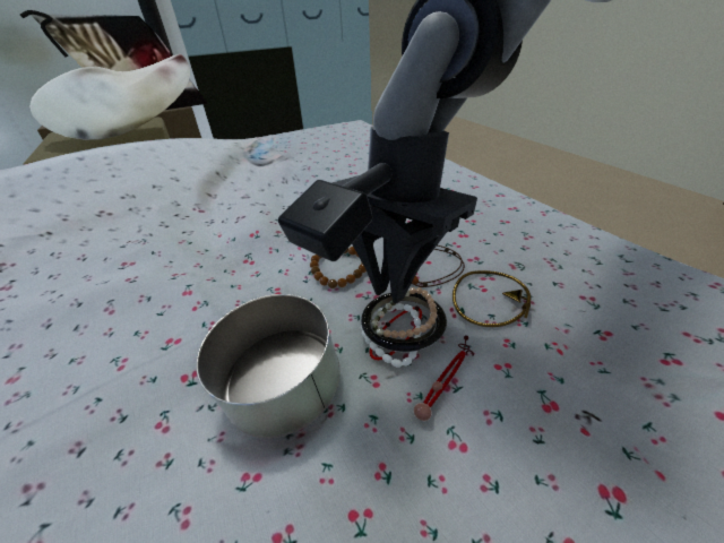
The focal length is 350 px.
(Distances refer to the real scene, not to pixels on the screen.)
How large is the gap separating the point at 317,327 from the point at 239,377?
0.08m

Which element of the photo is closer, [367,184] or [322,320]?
[367,184]

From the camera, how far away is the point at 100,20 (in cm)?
89.3

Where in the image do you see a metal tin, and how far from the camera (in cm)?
(272, 345), 31.9 cm

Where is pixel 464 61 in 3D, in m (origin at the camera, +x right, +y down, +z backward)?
(0.055, -0.113, -0.186)

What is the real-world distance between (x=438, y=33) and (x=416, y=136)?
6.0cm

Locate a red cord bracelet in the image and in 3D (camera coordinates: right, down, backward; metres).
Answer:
(423,408), at (0.045, 0.100, -0.251)

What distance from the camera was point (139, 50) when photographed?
0.96 m

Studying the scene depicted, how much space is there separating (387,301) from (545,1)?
0.25 metres

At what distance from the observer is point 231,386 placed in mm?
292

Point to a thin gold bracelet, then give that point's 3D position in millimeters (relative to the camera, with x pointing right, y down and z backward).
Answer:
(525, 307), at (150, 33, -318)

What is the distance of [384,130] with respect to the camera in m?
0.23

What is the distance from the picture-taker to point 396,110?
0.21 m

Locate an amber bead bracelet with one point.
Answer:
(316, 258)

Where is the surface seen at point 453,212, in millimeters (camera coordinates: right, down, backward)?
(62, -41, -238)

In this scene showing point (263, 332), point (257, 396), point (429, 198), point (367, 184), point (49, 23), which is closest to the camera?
point (367, 184)

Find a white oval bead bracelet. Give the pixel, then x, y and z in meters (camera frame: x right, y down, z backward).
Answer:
(394, 361), at (0.027, 0.076, -0.292)

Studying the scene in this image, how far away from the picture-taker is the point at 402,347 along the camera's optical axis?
11.59 inches

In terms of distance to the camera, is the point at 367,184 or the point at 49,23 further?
the point at 49,23

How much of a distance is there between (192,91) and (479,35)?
1.14 metres

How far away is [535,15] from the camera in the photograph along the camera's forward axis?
181 mm

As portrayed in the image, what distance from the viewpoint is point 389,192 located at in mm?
249
